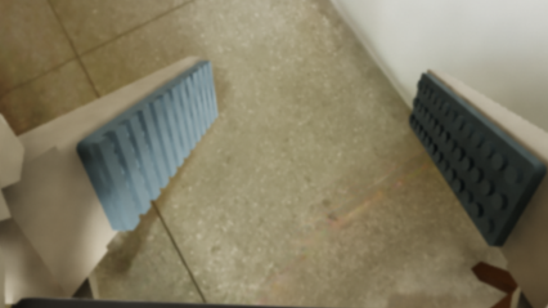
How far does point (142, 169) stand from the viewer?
0.060 metres

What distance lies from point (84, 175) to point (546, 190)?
73 millimetres

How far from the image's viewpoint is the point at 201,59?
3.59 inches

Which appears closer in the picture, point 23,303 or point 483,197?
point 23,303

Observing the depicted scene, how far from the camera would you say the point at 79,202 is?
4.8cm

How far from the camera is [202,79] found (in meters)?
0.085

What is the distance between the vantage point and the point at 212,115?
96mm

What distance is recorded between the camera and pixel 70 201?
0.153ft

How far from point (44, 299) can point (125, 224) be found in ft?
0.112

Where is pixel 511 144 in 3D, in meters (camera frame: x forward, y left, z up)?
(0.043, -0.043, 0.002)

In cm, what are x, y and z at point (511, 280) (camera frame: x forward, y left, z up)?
(59.6, -58.7, -30.8)

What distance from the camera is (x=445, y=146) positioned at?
2.57 inches

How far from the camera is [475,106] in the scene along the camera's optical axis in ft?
0.184

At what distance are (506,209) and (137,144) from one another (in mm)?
69

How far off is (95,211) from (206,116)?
1.76 inches

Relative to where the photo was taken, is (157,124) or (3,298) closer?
(3,298)

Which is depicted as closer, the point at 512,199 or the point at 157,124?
the point at 512,199

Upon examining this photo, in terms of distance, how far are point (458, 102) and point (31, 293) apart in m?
0.086

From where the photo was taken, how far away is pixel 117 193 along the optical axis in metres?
0.052

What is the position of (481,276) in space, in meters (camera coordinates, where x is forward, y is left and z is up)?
(0.702, -0.595, -0.344)
